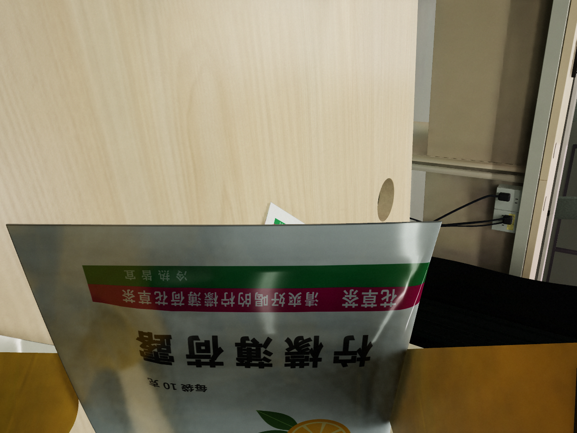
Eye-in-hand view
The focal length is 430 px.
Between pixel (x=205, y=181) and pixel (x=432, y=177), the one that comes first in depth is pixel (x=205, y=181).
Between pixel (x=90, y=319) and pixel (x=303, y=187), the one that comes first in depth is pixel (x=90, y=319).
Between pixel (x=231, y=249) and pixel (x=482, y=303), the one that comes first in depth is pixel (x=231, y=249).
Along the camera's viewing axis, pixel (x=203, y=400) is 85 millimeters out.
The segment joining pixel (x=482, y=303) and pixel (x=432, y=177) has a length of 530 millimeters.
